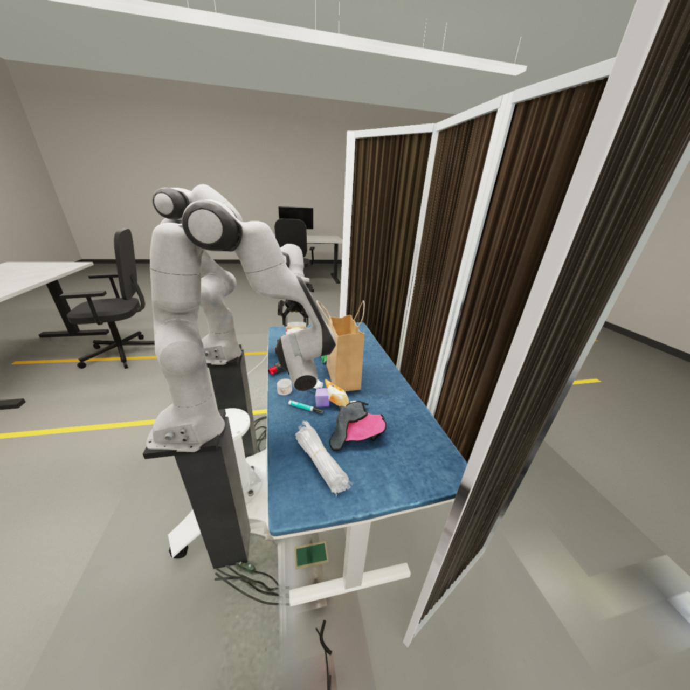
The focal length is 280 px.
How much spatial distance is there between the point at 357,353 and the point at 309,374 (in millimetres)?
315

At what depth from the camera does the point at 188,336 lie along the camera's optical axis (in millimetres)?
705

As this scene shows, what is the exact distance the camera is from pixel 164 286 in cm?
66.7

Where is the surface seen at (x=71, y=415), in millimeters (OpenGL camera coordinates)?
(-1913, -492, -1963)

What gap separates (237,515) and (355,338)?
82.4 centimetres

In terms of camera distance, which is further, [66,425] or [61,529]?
[66,425]

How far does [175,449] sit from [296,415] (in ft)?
1.265

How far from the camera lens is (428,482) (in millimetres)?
815

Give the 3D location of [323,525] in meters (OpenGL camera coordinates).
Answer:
(-0.053, -0.451, -0.702)

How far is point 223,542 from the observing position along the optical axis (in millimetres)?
1131

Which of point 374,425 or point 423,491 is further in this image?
point 374,425

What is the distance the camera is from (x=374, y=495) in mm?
770

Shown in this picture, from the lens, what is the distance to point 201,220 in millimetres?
583

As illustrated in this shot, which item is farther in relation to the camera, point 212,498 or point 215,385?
point 215,385

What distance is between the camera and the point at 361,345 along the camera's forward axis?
1.097m

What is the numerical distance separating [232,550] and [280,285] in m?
1.136

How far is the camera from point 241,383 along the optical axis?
1377mm
